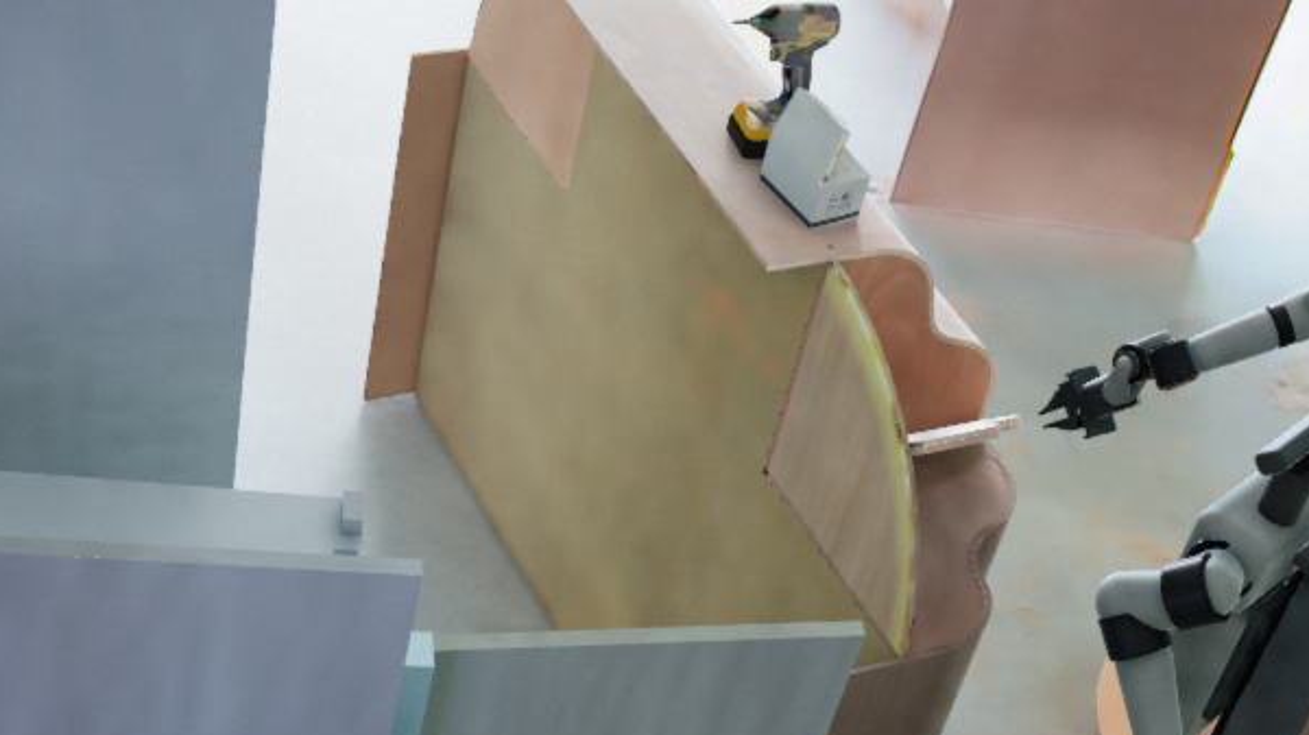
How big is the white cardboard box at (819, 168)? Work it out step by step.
Actual size ≈ 17.3 cm
Edges: (775, 124), (860, 209)
Size in pixels = √((860 - 775)² + (209 - 124)²) = 120 px
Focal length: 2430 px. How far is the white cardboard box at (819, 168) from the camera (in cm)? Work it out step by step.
Distance = focal length × actual size / size in pixels = 2430 × 17.3 / 120 = 350.3 cm
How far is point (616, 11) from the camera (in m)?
3.80
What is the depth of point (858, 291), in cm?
355.8
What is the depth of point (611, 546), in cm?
430.2
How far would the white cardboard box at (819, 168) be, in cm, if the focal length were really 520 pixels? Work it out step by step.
Distance = focal length × actual size / size in pixels = 520 × 17.3 / 120 = 75.0 cm
